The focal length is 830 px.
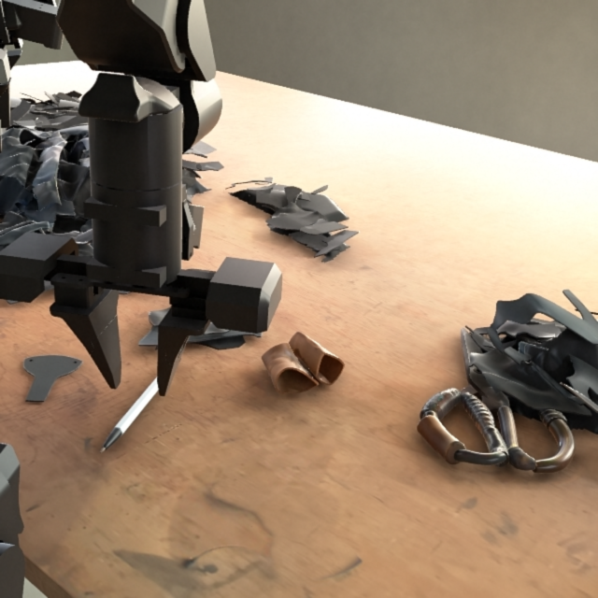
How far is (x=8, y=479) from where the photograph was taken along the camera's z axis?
0.329 m

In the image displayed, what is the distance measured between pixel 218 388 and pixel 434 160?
0.819 meters

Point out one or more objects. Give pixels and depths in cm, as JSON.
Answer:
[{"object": "shears", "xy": [507, 447], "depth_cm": 61.7}, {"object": "curled leather sleeve", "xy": [323, 365], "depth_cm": 71.6}]

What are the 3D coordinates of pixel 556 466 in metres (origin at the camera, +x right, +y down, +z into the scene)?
(0.187, 0.122, 0.602)

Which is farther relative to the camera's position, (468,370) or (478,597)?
(468,370)

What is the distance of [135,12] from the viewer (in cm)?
43.1

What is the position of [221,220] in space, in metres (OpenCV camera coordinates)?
(-0.097, -0.098, 1.048)

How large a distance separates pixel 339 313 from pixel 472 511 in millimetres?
305

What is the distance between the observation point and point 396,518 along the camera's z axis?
0.552 meters

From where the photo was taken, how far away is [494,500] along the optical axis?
576 mm

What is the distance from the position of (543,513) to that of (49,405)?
1.227 feet

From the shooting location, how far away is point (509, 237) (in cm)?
106.5

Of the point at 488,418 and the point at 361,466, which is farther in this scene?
the point at 488,418

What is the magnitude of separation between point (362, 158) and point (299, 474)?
0.862 m

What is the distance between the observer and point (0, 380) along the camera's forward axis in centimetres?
67.2

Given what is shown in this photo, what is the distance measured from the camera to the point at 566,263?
3.264 feet

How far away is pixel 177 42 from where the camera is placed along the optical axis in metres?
0.471

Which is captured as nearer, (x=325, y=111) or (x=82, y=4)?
(x=82, y=4)
